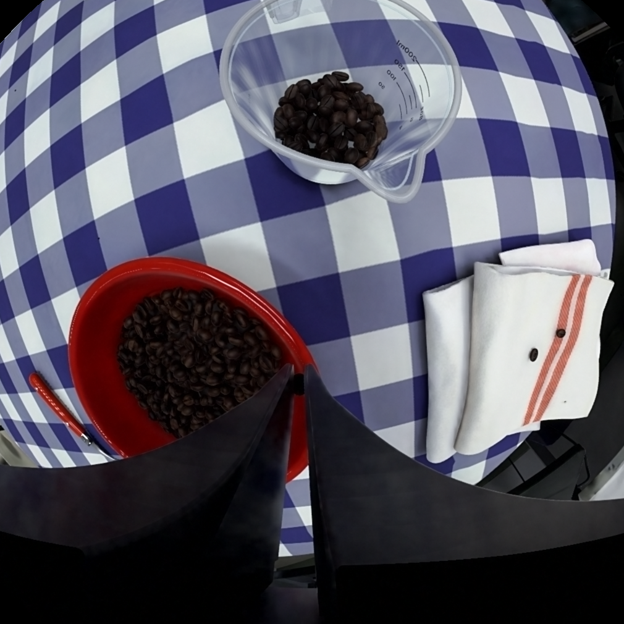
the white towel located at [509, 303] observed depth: 13.4 cm
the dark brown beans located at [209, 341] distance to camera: 16.7 cm
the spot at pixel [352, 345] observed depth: 18.7 cm
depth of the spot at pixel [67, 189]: 15.0 cm
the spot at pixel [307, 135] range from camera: 12.9 cm
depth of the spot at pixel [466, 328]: 16.4 cm
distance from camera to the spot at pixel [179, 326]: 16.4 cm
